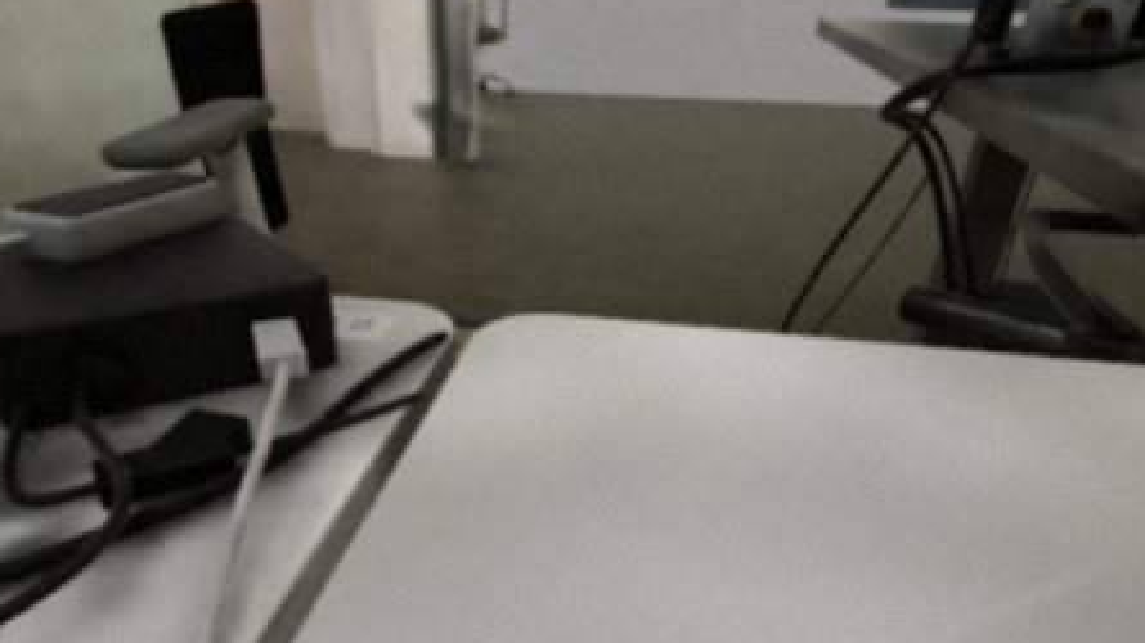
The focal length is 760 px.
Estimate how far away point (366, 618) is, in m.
0.203
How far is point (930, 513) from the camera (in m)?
0.246
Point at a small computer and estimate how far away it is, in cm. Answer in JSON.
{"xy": [225, 271], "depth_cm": 30.8}
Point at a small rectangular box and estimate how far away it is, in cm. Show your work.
Pixel: (99, 225)
Endpoints: (28, 237), (221, 196)
Span in pixels = sqrt((221 - 28)^2 + (237 - 196)^2) = 197 px
Actual span ≈ 8.2 cm
Distance = focal length * actual span / span in pixels = 760 * 8.2 / 197 = 31.6 cm
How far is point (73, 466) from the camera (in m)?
0.260
